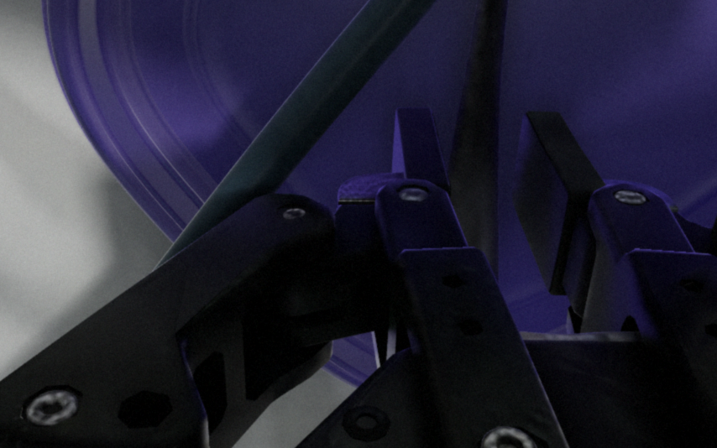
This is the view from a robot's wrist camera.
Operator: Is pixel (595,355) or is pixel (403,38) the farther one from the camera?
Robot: pixel (403,38)
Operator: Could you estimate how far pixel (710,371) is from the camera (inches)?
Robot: 3.3
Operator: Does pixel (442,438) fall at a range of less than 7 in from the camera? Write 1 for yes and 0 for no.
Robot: 1
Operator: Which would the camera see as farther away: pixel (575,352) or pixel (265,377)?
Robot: pixel (265,377)
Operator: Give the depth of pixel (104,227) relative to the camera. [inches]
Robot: 7.4
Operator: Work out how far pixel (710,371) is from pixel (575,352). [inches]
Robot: 0.7
